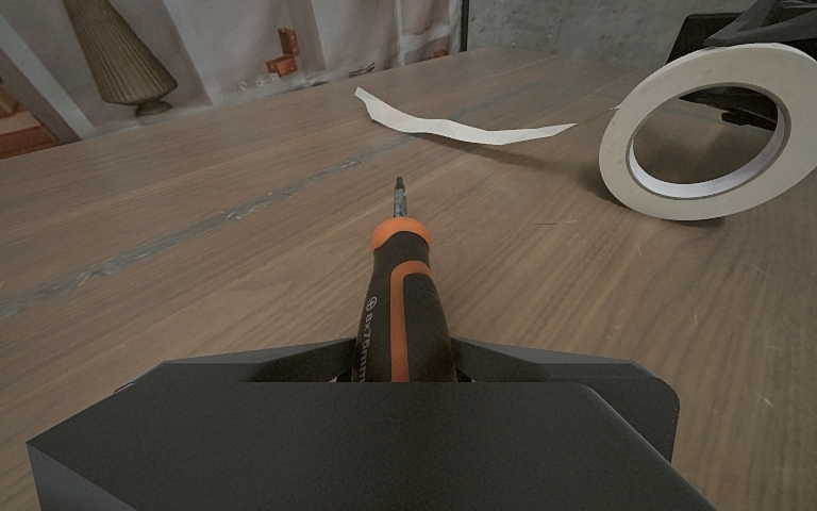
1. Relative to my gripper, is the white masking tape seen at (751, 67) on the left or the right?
right
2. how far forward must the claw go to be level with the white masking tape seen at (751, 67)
73 mm
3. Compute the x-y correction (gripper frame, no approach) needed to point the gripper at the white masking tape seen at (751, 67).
205 mm to the right, then 142 mm up
